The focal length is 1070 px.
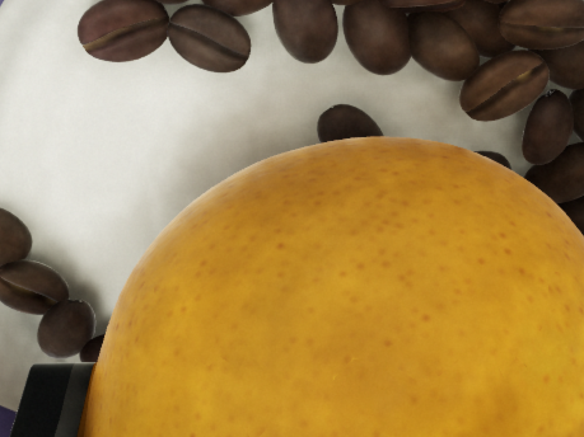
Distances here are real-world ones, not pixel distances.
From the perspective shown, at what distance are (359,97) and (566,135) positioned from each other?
2.8 centimetres

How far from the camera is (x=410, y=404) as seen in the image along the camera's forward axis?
0.092m

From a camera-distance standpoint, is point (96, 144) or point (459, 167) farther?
point (96, 144)

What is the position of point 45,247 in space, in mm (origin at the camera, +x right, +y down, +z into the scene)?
(-36, 4, 157)

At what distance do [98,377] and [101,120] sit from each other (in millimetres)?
44

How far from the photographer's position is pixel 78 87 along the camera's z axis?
0.145 meters

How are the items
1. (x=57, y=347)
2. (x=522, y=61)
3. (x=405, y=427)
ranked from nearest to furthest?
(x=405, y=427) → (x=522, y=61) → (x=57, y=347)

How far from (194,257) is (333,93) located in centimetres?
4.4

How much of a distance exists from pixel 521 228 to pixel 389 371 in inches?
0.87

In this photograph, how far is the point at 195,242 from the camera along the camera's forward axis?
107 mm

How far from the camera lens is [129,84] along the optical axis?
0.143 m

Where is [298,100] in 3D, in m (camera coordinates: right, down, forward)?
(0.001, -0.016, 0.142)

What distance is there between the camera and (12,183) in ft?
0.498

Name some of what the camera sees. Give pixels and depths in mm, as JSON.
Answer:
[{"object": "coffee bean", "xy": [375, 28], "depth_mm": 131}]

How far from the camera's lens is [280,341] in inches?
3.79

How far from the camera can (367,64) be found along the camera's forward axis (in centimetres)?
13.5

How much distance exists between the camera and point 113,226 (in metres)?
0.154

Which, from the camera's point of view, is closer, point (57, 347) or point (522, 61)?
point (522, 61)
